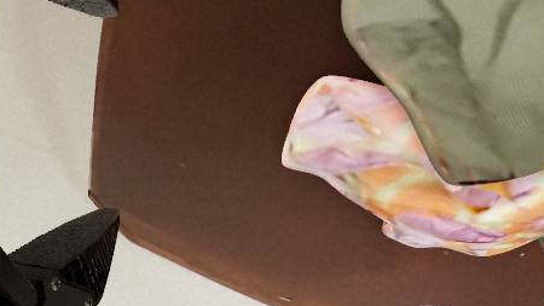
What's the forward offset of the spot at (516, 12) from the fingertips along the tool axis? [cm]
~5 cm

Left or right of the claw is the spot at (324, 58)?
right

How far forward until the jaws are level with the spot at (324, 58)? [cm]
~18 cm

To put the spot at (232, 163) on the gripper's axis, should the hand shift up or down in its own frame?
down

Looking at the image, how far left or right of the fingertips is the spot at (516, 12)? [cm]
24 cm right

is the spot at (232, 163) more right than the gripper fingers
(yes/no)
yes

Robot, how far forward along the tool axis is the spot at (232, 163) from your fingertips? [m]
~0.27 m

